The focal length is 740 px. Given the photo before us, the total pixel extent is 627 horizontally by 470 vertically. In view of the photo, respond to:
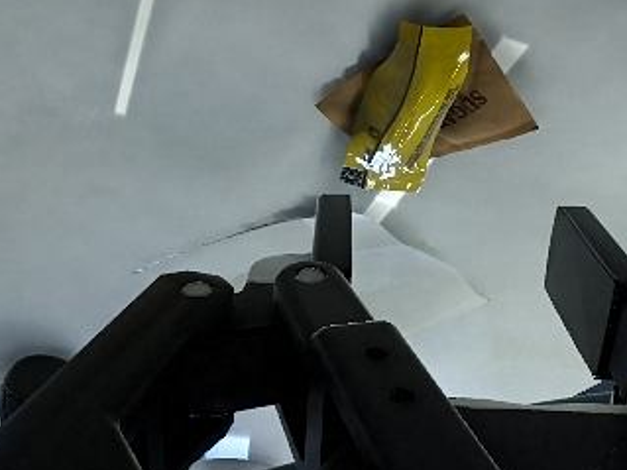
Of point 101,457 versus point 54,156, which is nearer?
point 101,457

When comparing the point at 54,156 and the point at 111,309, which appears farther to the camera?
the point at 111,309

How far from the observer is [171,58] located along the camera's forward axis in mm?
223

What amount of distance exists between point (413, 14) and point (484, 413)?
136 mm

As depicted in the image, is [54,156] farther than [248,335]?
Yes

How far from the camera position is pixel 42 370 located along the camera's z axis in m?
0.412

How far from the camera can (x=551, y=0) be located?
198 mm

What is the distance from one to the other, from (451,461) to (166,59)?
17.4cm

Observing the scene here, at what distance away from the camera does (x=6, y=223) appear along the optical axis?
30.9 cm

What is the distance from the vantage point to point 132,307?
11.4cm

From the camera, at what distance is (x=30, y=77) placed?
9.19 inches

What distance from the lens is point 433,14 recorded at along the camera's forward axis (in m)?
0.204

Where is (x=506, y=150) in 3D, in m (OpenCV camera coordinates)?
(0.067, -0.030, 0.255)

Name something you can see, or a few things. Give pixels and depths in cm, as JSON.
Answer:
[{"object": "snack packet", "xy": [411, 128], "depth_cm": 21.6}]

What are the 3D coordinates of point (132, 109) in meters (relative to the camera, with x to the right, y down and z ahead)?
(-0.059, -0.041, 0.244)

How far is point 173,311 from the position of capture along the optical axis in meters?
0.114

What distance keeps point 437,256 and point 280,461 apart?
345 millimetres

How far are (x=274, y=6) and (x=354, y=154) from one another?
0.059 meters
